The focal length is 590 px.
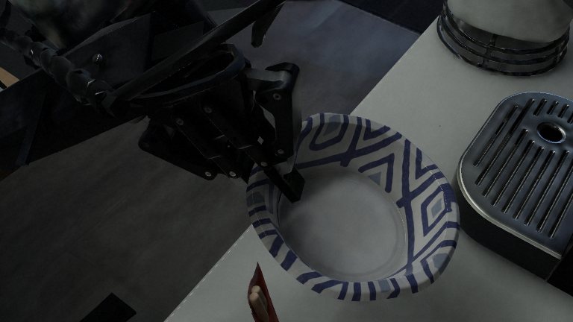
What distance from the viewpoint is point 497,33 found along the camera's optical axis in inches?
27.56

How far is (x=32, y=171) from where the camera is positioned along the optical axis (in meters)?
1.706

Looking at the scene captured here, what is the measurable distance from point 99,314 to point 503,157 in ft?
3.196

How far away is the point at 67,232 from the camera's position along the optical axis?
5.163ft

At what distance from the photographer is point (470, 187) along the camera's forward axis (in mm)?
551

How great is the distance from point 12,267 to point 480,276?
4.283 feet

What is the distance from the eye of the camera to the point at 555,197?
21.67 inches

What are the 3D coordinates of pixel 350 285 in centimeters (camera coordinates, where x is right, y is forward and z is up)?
(4.1, 37.8, -8.0)

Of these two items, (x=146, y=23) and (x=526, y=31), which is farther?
(x=526, y=31)

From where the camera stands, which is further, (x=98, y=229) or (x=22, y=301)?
(x=98, y=229)

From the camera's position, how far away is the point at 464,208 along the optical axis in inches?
21.80

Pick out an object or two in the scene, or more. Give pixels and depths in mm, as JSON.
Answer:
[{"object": "red chopstick sleeve", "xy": [265, 305], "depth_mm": 275}, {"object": "paper towel holder", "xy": [561, 53], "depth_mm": 751}, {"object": "patterned paper bowl", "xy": [380, 218], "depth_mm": 459}]

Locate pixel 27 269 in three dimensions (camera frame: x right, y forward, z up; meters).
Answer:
(-0.651, 1.498, -0.273)

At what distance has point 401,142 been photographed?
0.463 m

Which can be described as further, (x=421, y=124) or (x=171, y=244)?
(x=171, y=244)

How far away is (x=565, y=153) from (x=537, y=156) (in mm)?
30

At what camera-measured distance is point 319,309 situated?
0.511m

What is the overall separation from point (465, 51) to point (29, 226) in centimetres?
127.0
